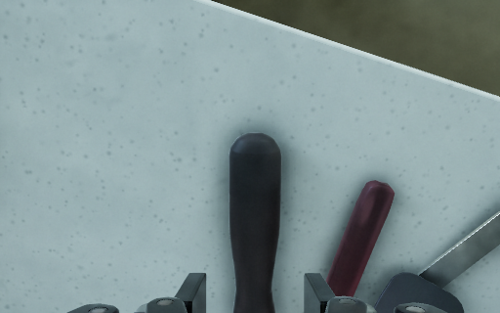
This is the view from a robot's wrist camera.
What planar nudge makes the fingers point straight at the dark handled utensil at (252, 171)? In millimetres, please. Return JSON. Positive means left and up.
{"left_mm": 1, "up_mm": 52}
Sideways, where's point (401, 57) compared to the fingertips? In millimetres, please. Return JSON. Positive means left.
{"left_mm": -147}
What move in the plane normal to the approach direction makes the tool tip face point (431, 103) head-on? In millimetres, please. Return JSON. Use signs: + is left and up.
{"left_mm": -96, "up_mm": 89}
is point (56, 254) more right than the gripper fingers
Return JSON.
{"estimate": false}
